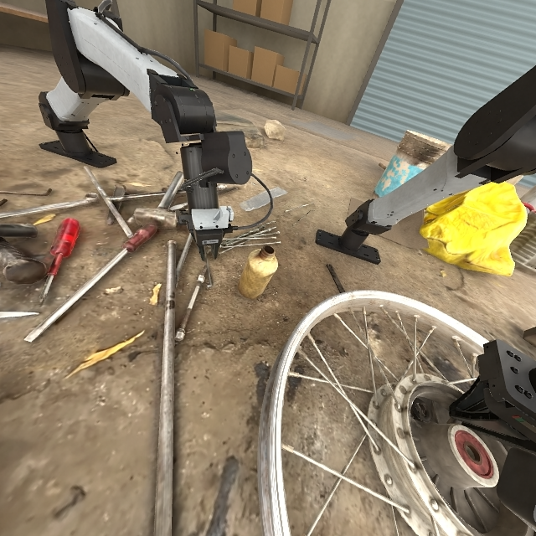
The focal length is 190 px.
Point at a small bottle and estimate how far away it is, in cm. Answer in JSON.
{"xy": [264, 264], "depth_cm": 31.5}
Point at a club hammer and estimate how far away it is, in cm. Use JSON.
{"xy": [163, 217], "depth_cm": 43.7}
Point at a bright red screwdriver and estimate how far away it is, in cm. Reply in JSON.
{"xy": [69, 229], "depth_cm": 36.2}
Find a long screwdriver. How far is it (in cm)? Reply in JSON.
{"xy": [57, 313], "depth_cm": 27.9}
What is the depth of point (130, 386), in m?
0.240
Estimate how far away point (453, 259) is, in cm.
64.0
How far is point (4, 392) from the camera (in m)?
0.216
